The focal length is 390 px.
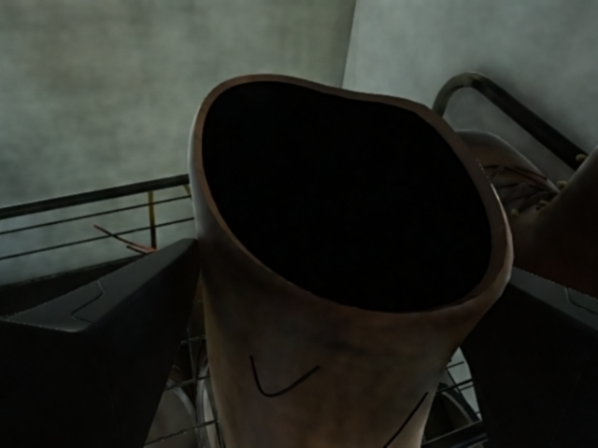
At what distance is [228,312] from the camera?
0.088 metres

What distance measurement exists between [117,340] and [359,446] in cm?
6.3

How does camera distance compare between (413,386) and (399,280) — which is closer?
(413,386)

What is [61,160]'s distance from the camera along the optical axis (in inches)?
23.40

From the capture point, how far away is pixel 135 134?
608 millimetres

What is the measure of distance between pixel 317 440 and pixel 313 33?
0.605 meters

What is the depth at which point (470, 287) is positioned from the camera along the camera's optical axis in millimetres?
75

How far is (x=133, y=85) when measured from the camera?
55.0 cm

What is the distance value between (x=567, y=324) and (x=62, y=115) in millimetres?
640

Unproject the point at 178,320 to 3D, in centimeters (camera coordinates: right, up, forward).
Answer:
(-2.9, -2.3, 9.2)

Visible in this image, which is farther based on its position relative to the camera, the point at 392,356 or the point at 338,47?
the point at 338,47

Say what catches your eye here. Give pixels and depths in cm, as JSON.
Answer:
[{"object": "brown boot", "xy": [307, 253], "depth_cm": 26.5}]

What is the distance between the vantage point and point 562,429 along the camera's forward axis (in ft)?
0.224

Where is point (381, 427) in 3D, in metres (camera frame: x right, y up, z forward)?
(0.019, -0.046, 0.089)

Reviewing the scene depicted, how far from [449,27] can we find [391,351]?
0.445m

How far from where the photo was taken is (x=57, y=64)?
49.5cm

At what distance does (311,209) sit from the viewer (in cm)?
23.7

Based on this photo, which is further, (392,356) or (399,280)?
(399,280)
